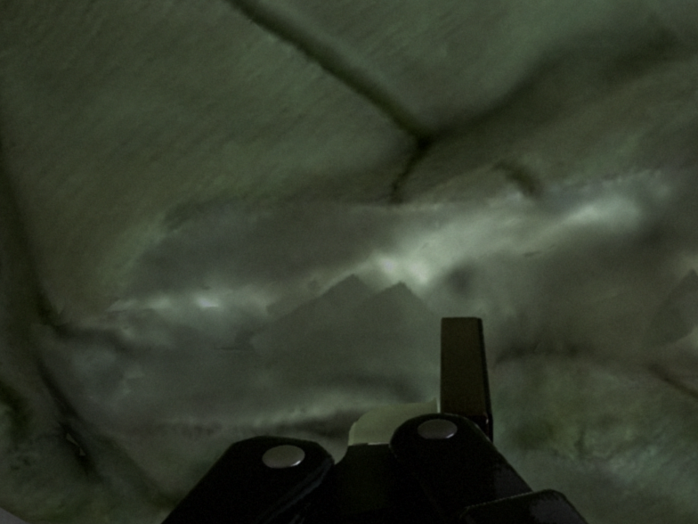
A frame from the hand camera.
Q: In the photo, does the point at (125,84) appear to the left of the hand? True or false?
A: True
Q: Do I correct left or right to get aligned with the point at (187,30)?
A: left
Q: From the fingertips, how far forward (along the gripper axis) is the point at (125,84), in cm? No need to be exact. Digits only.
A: 7
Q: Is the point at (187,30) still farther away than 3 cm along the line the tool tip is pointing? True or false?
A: True
